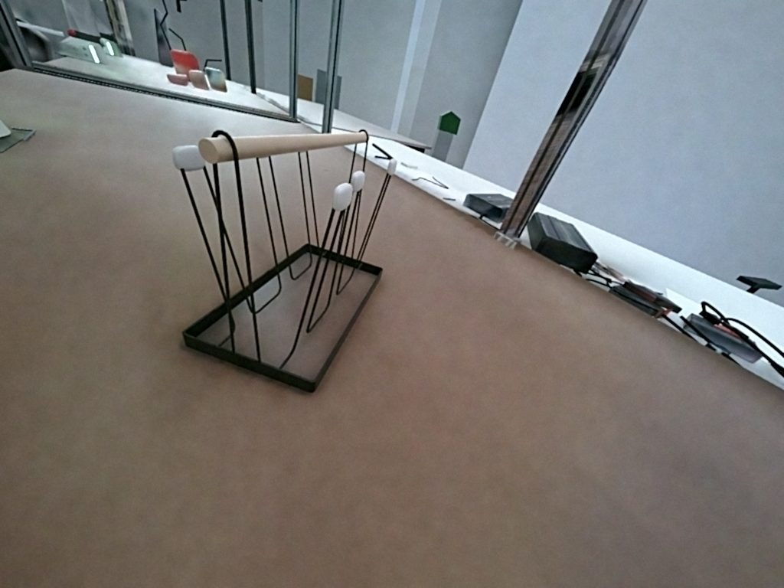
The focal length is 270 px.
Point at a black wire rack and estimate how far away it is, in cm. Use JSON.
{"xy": [293, 316], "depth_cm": 30.4}
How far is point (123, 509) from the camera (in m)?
0.15
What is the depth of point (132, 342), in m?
0.23
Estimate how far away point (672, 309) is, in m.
0.53
